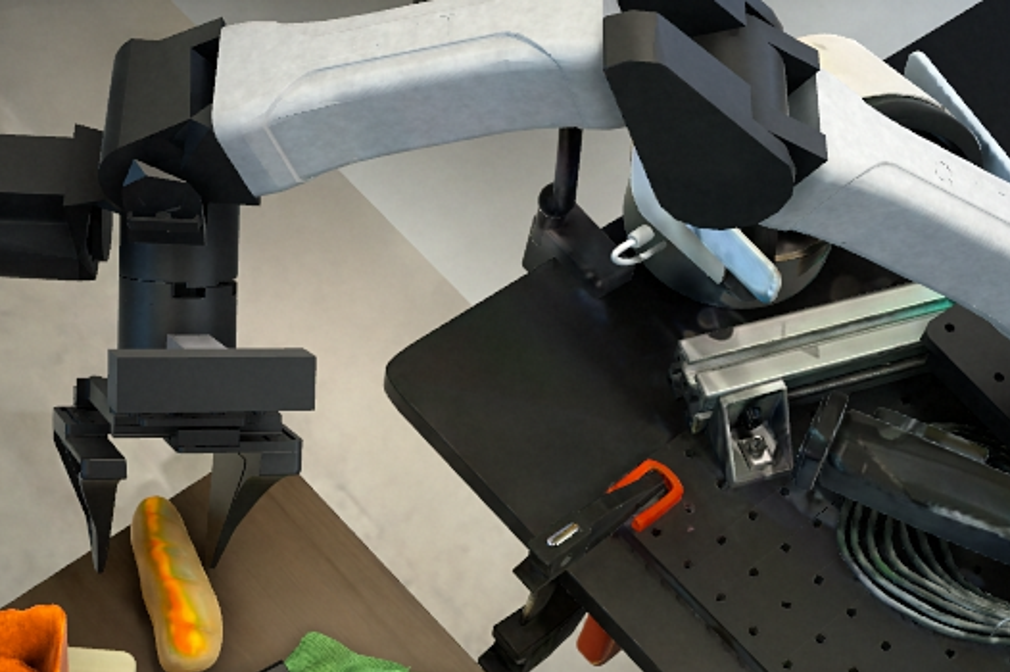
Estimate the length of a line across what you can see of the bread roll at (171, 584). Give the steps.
Real span ≈ 3.4 cm
Edge pixels: (142, 592), (207, 576)
Apparent span = √((207 − 142)² + (592 − 576)²) = 67 px
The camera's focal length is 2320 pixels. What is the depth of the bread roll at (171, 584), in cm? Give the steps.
Distance from the camera = focal length × real span / apparent span = 2320 × 3.4 / 67 = 117.7 cm
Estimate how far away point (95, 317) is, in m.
2.146
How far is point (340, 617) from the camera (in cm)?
121.0
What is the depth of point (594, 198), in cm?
233.7
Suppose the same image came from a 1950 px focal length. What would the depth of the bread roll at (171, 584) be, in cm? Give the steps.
Distance from the camera = focal length × real span / apparent span = 1950 × 3.4 / 67 = 99.0 cm
